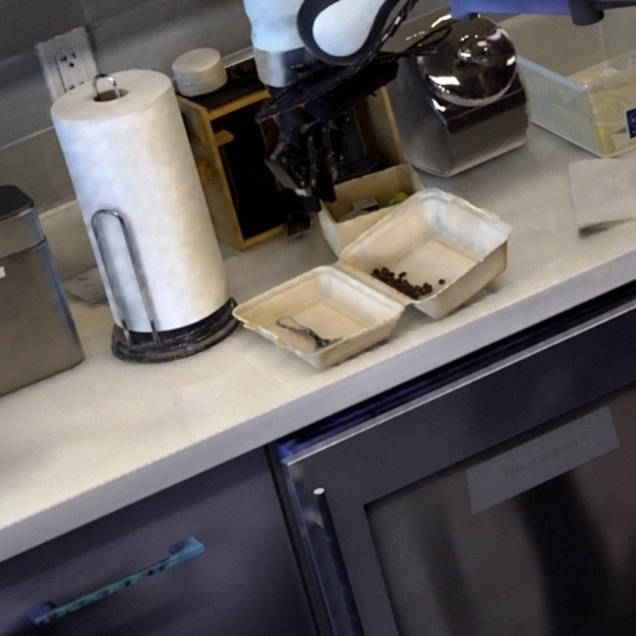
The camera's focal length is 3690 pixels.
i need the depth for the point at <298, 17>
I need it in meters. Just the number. 4.26
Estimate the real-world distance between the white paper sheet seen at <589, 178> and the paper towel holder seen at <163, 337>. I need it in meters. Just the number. 0.59
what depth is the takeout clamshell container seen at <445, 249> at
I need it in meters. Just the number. 4.52
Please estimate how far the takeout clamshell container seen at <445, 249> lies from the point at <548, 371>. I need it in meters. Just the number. 0.23
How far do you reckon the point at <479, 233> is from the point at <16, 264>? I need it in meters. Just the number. 0.56
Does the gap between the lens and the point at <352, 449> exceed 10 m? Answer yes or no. no
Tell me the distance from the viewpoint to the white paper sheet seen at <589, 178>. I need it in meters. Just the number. 4.65
